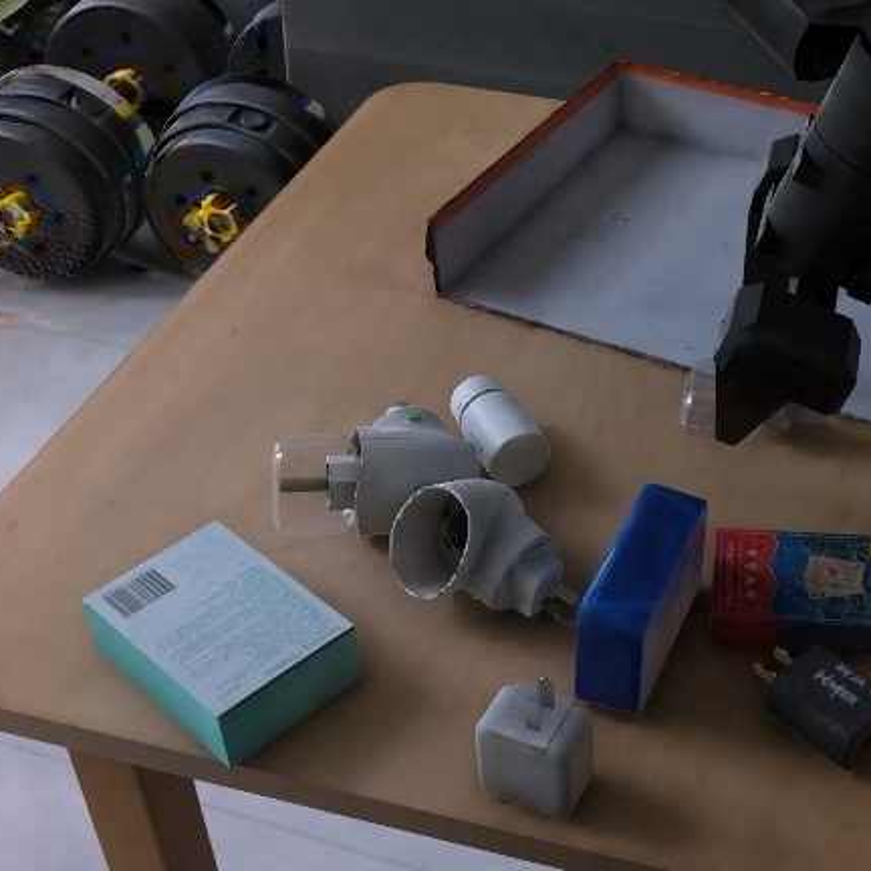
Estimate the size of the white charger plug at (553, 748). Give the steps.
Actual span: about 5.1 cm
Endpoints: (480, 721), (594, 763)
Apparent span = sqrt((594 - 480)^2 + (763 - 721)^2) = 121 px
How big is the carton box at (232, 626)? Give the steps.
Actual span: about 7.6 cm
Endpoints: (161, 706), (283, 570)
Apparent span = sqrt((283 - 161)^2 + (706 - 570)^2) = 183 px
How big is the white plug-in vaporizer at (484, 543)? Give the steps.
Actual span: about 7.4 cm
Endpoints: (391, 528), (554, 555)
Apparent span = sqrt((554 - 391)^2 + (555 - 528)^2) = 165 px
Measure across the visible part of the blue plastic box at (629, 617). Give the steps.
Actual span: about 10.1 cm
Endpoints: (590, 703), (686, 494)
Apparent span = sqrt((686 - 590)^2 + (703 - 494)^2) = 230 px
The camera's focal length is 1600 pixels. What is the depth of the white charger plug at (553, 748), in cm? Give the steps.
Distance from the camera = focal length * actual span / apparent span = 1600 * 5.1 / 121 = 67.4 cm
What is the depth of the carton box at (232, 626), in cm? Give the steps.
Distance from the camera = focal length * actual span / apparent span = 1600 * 7.6 / 183 = 66.4 cm
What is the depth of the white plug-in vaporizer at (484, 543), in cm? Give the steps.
Distance from the camera = focal length * actual span / apparent span = 1600 * 7.4 / 165 = 71.8 cm
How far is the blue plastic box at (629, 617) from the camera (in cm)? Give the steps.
Distance from the camera = focal length * actual span / apparent span = 1600 * 10.1 / 230 = 70.3 cm
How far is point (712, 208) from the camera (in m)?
1.006
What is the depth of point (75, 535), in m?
0.770
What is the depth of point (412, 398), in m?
0.856
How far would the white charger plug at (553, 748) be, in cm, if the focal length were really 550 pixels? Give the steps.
Distance from the camera = focal length * actual span / apparent span = 550 * 5.1 / 121 = 23.2 cm
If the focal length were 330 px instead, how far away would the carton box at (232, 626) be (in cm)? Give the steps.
Distance from the camera = focal length * actual span / apparent span = 330 * 7.6 / 183 = 13.7 cm
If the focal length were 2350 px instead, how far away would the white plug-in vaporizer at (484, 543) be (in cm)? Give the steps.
Distance from the camera = focal length * actual span / apparent span = 2350 * 7.4 / 165 = 105.4 cm
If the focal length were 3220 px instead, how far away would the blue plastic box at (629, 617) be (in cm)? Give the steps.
Distance from the camera = focal length * actual span / apparent span = 3220 * 10.1 / 230 = 141.4 cm
